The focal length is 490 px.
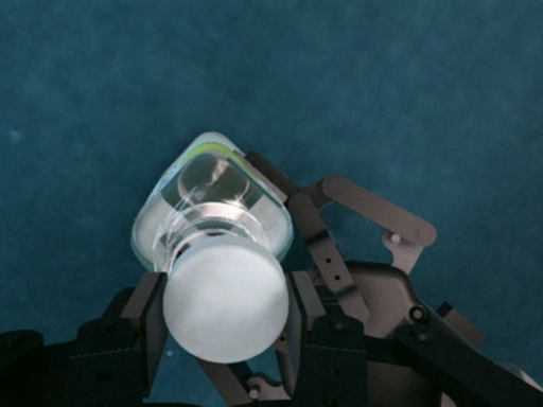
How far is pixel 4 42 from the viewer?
317 mm

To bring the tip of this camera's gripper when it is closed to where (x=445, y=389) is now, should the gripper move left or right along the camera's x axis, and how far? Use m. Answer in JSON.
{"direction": "right", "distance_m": 0.049}

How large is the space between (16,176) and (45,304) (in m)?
0.095

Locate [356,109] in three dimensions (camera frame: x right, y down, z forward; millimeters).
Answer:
(61, -67, 347)

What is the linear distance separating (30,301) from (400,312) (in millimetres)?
266

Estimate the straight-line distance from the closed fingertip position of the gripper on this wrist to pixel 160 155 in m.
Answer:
0.208

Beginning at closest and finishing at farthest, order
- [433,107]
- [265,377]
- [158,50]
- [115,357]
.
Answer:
1. [115,357]
2. [265,377]
3. [158,50]
4. [433,107]

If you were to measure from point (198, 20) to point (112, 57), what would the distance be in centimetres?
6.2

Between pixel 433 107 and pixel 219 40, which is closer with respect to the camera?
pixel 219 40

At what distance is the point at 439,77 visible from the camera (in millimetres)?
347

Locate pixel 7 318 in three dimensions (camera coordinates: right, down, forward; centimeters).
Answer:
(-19.1, 8.3, 35.3)

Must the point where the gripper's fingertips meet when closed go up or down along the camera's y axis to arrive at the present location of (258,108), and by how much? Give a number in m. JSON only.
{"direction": "up", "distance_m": 0.099}

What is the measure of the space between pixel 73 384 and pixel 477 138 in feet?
1.125

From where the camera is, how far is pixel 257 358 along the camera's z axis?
37.8 cm

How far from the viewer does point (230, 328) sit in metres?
0.149

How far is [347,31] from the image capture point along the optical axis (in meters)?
0.335

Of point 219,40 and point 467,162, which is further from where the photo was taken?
point 467,162

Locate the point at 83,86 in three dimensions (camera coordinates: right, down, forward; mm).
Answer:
(-126, -79, 327)

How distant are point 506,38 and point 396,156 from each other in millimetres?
113

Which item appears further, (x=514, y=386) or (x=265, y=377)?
(x=265, y=377)

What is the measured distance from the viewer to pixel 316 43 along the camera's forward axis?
0.335m

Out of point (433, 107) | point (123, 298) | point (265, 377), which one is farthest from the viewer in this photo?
point (433, 107)

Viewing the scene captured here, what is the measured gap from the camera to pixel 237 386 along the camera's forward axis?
241mm

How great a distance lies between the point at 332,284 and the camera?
23.0 centimetres

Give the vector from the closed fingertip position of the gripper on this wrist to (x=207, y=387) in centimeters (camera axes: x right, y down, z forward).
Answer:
(-3.6, 11.0, 22.4)

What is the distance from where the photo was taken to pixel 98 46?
323 mm

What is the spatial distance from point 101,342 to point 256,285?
0.053m
